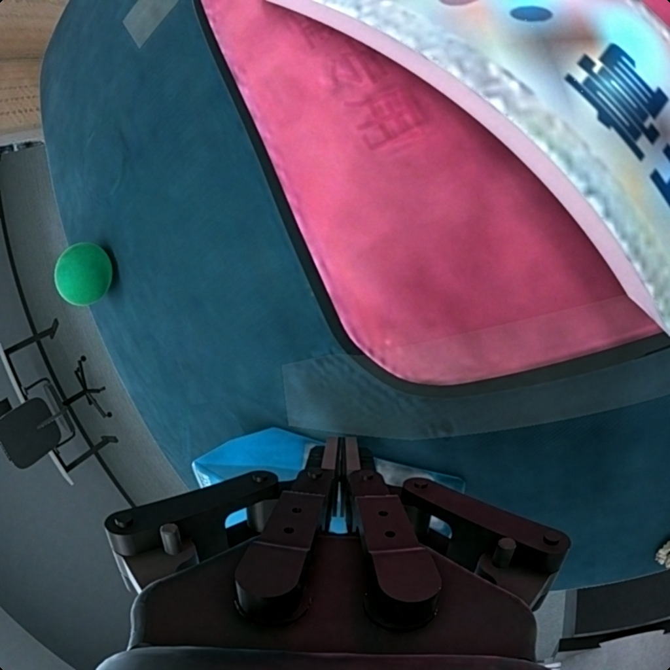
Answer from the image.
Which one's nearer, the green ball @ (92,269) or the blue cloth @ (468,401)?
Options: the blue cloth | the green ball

the blue cloth

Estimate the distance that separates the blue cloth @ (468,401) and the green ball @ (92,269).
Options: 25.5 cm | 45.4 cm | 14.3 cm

25.5 cm

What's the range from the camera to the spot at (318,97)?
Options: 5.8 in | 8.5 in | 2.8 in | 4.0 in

4.0 in

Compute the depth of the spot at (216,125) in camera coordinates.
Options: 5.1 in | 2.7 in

5.1 in

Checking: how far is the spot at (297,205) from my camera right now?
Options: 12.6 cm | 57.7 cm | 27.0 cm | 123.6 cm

12.6 cm

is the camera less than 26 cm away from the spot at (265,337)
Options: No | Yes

Yes

